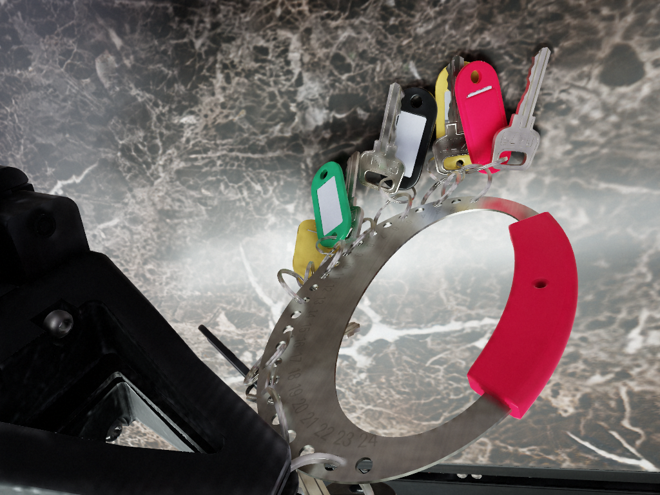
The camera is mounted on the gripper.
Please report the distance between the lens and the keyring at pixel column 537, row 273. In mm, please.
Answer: 135 mm.
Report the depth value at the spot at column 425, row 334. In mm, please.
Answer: 276 mm.
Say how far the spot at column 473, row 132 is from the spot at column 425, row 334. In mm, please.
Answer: 125 mm.
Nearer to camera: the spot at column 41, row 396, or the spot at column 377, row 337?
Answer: The spot at column 41, row 396.
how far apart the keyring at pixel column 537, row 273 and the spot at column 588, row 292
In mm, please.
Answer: 130 mm.
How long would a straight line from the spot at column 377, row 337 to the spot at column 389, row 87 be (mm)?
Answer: 147 mm.
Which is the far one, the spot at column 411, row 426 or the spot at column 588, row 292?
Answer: The spot at column 411, row 426.
